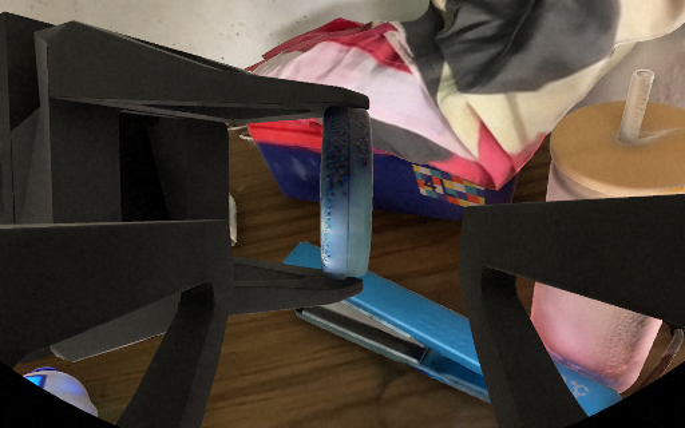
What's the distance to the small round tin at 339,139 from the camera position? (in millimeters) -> 107 mm
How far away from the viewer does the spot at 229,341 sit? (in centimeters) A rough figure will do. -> 41 cm
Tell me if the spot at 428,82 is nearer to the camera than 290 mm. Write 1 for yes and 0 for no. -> 0
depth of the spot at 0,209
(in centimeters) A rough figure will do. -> 15 cm
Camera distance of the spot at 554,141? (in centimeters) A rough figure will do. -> 24 cm
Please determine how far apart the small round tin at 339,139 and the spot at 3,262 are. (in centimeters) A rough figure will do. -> 8 cm
